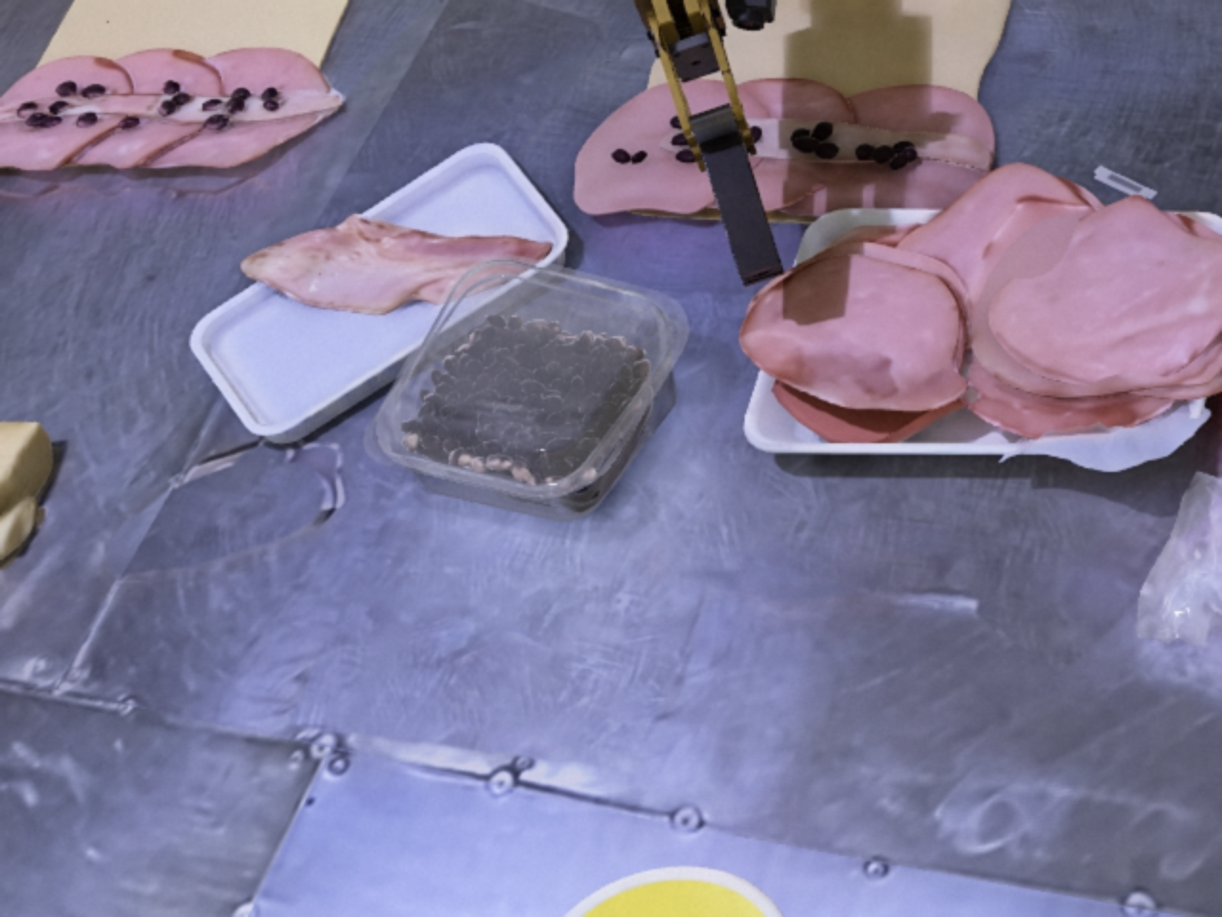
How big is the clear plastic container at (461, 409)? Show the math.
True size ≈ 13.9 cm
Edge pixels: (408, 356), (662, 421)
Size in pixels = √((662 - 408)² + (421 - 356)²) = 262 px
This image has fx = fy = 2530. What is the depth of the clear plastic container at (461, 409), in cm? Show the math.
Depth = focal length · true size / size in pixels = 2530 · 13.9 / 262 = 134.2 cm
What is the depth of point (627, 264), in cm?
144.5
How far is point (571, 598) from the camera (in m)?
1.302
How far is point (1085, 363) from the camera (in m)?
1.256
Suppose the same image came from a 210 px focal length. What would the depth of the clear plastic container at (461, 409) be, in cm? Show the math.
Depth = focal length · true size / size in pixels = 210 · 13.9 / 262 = 11.1 cm
